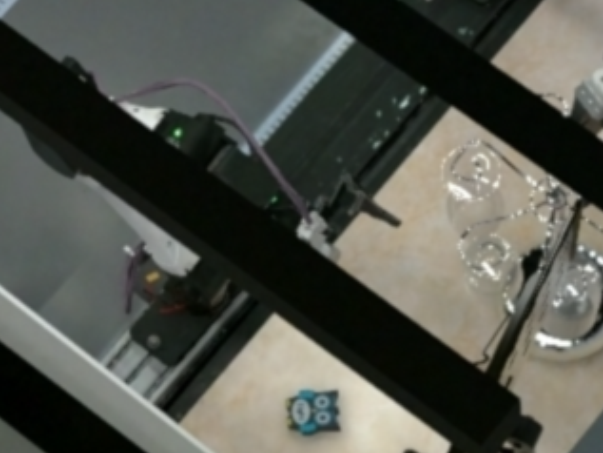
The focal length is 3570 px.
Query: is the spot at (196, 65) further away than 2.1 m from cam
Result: Yes.
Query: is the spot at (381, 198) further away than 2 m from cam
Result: Yes.
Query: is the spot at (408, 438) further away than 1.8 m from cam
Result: Yes.
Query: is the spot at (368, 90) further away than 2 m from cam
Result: Yes.
